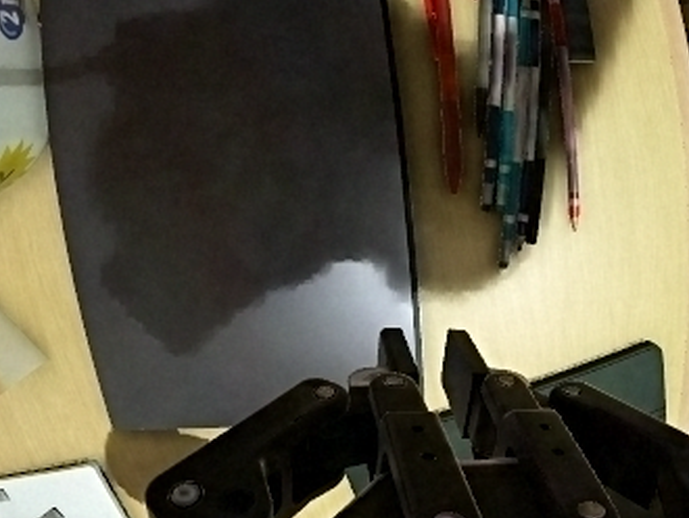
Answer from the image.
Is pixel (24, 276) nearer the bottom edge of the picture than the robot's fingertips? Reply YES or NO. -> NO.
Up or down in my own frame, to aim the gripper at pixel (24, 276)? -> Down.
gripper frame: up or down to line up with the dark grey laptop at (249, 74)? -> Up.
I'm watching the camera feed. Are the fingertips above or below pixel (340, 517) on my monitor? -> Above.
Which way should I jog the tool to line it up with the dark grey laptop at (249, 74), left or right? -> Left.
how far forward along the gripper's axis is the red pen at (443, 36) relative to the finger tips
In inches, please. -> 5.7 inches.
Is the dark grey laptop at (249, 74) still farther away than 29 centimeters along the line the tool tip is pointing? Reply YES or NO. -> NO.
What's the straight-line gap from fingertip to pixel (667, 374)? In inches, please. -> 10.9 inches.
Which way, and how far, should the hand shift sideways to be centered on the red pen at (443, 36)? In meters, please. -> Right 0.033 meters.
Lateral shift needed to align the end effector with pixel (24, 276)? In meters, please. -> Left 0.272 meters.
